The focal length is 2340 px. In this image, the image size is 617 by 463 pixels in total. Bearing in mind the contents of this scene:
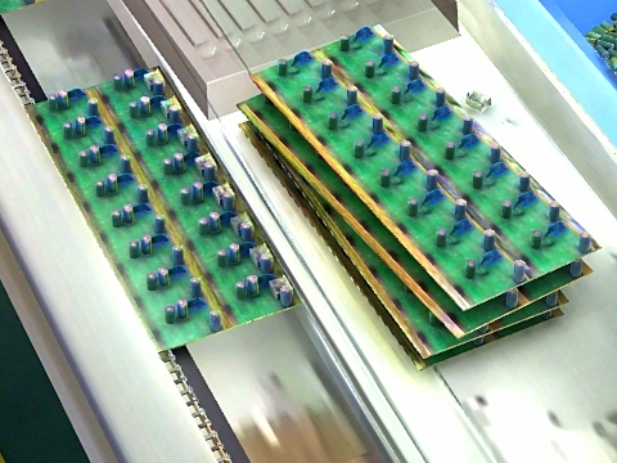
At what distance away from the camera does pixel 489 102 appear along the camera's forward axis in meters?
1.522

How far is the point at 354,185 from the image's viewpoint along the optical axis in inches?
55.36

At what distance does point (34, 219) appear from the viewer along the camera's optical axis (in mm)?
1467

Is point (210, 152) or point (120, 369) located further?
point (210, 152)

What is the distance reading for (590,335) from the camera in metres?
1.375

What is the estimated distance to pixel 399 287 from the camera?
138.2cm

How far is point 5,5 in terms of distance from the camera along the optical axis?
5.342 ft

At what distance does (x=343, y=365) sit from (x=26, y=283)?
8.28 inches

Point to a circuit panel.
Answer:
(437,160)

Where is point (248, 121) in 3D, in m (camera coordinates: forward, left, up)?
(1.513, 0.039, 0.071)

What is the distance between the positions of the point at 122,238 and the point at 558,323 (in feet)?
0.916

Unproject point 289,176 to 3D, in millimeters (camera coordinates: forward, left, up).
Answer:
(1474, 12, 34)

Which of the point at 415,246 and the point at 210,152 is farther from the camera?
the point at 210,152

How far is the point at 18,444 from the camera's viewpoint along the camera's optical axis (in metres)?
2.315

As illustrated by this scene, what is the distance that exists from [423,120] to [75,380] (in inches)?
10.45

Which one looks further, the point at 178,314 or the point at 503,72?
the point at 503,72

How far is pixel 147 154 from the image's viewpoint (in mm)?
1514
